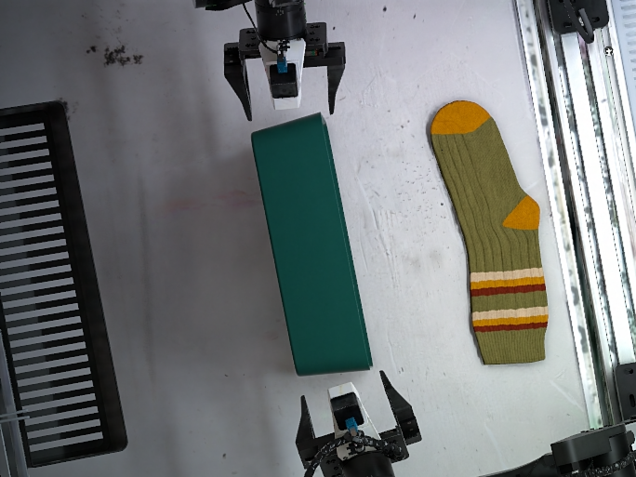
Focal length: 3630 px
Input: Width across the green sock near (512,250), please.
Output: 0.3 ft
Input: Give me the direct distance from the dark green plastic box near (314,233) to the dark grey hanging basket near (89,320).
Output: 1.0 ft
Input: What's the distance from my viewpoint to the dark green plastic box?
Output: 13.8 ft
Input: From the image, estimate how long the green sock near (512,250) really is.
Output: 1.1 ft
Input: Quick one: depth of the green sock near (512,250)?
Output: 14.5 ft
Input: What's the range from the camera to the dark grey hanging basket?
Output: 13.3 ft
